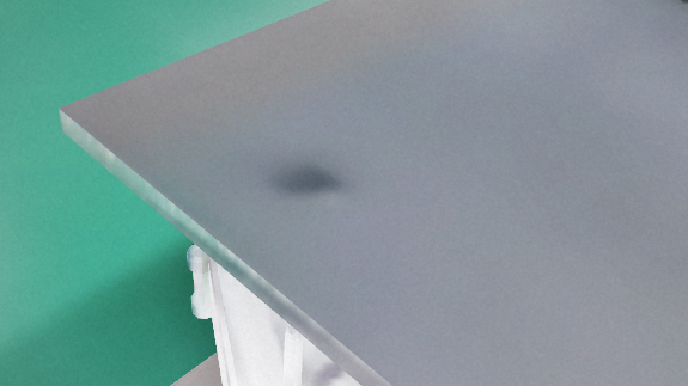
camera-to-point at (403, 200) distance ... 17.3 centimeters.
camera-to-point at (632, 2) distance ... 22.7 centimeters.
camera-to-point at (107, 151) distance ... 17.7 centimeters.
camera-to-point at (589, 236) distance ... 17.0 centimeters.
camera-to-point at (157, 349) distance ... 22.8 centimeters.
